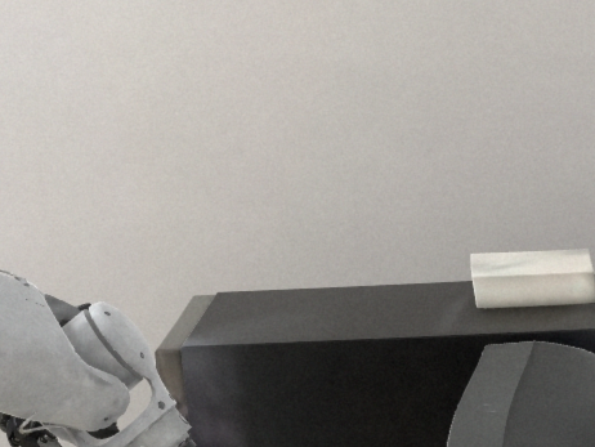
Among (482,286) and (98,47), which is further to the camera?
(98,47)

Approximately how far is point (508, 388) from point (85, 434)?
0.407 m

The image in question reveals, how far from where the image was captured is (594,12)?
4149 mm

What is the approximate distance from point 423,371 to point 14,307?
0.619 m

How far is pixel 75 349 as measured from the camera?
2361mm

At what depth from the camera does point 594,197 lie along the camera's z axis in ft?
13.860

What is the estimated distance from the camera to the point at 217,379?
2843mm

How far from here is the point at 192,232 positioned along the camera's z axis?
4339mm

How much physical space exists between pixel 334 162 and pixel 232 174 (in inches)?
6.04

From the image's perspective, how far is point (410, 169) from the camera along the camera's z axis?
4257 mm

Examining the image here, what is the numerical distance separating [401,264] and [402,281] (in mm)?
26

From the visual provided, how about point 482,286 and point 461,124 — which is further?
point 461,124

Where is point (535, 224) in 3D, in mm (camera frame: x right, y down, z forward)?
(346, 2, 4250)

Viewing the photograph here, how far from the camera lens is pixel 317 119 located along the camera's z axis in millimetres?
4259

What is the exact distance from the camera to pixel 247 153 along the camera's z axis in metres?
4.291

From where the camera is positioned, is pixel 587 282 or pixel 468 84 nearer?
pixel 587 282

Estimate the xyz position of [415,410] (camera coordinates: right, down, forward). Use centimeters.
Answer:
(11.3, 18.0, 281.3)
